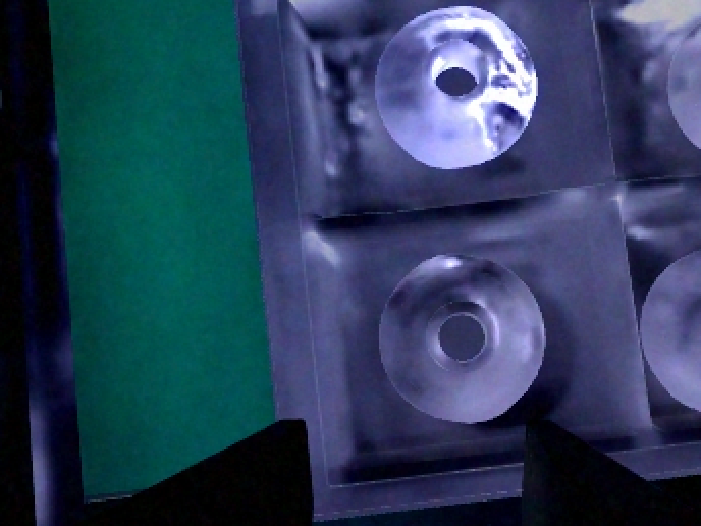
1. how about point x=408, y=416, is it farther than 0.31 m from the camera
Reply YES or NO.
NO
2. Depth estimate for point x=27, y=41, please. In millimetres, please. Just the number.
205
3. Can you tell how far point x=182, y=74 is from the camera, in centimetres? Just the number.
20.4
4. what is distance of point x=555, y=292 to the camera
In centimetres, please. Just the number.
15.5
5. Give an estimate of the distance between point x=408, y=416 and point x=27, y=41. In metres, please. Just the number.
0.148
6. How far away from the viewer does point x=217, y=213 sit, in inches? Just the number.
7.7
